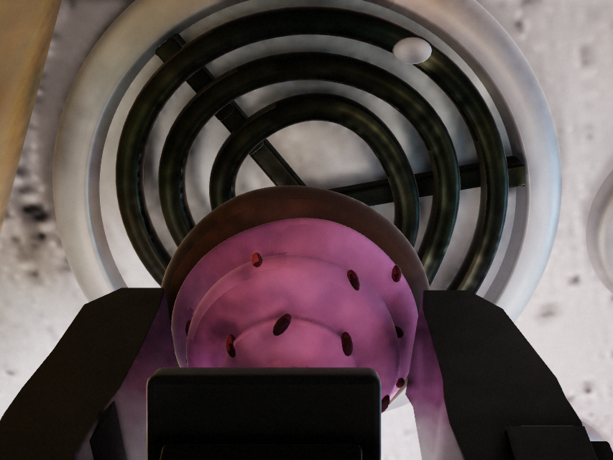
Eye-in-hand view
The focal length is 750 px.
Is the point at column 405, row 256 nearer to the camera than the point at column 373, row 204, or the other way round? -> Looks like the point at column 405, row 256.
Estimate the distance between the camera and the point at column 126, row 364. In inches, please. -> It's 4.3 inches away.
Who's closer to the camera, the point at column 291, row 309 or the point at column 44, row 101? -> The point at column 291, row 309 is nearer the lens.
